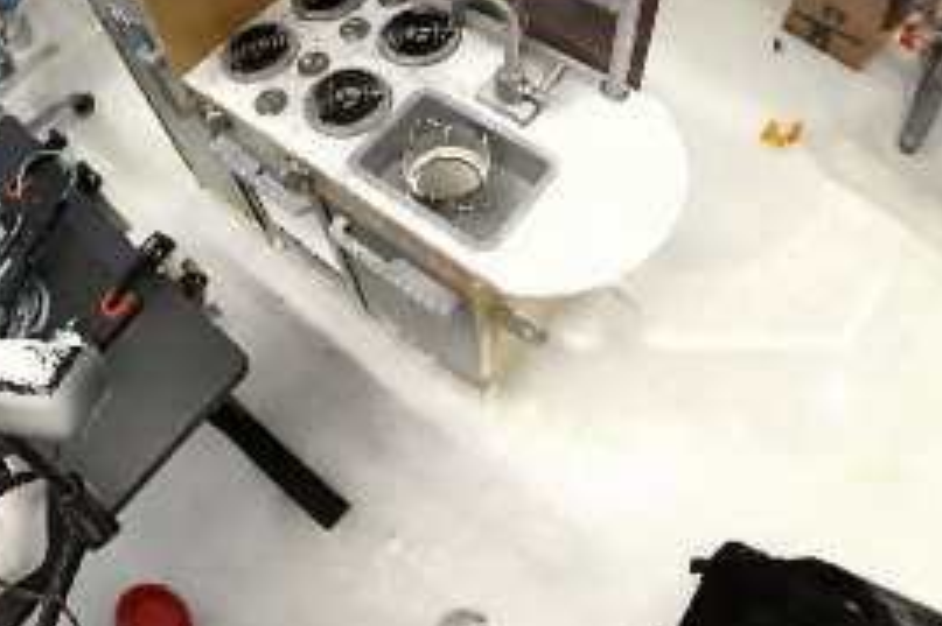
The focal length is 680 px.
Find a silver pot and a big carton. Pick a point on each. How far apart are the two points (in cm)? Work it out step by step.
Silver pot: at (425, 166), depth: about 100.3 cm
Big carton: at (852, 26), depth: about 160.7 cm
Difference across the image: about 127.2 cm
Depth difference = 160.7 - 100.3 = 60.4 cm
Straight-line distance = sqrt(difference across the image^2 + depth difference^2) = sqrt(127.2^2 + 60.4^2) = 140.8 cm
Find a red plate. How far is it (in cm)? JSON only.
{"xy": [166, 624], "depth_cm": 112.7}
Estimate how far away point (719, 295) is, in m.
1.417
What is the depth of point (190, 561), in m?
1.210
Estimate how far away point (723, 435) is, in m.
1.273
